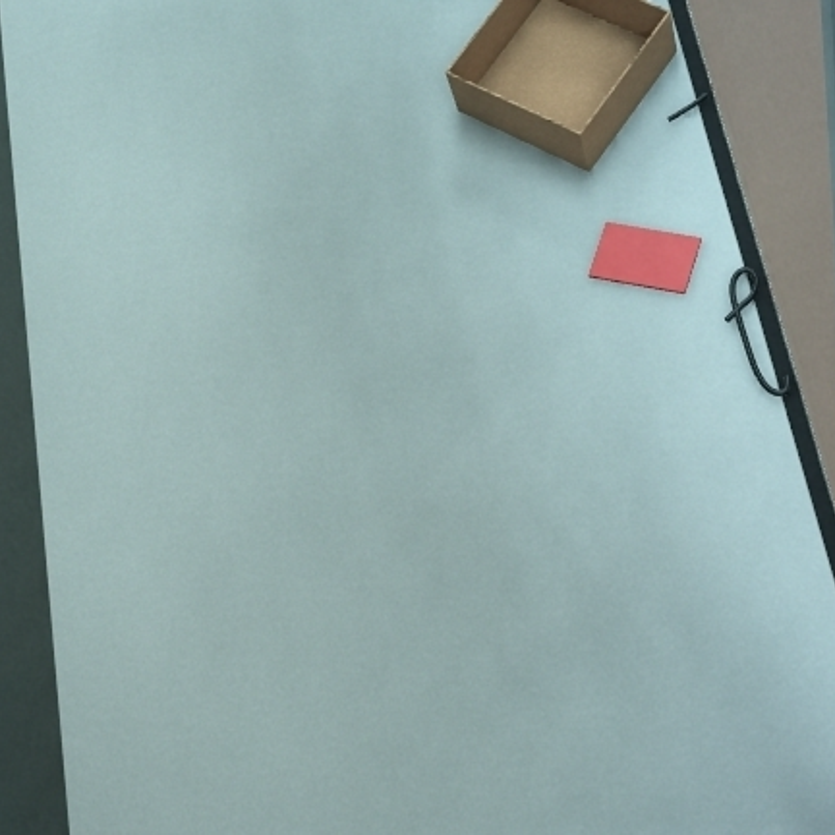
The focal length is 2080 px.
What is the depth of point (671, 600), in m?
1.926
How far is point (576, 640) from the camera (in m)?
1.931
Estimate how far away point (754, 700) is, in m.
1.865
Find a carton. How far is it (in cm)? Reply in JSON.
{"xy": [573, 47], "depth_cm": 222.5}
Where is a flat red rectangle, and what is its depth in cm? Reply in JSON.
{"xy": [623, 242], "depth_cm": 210.3}
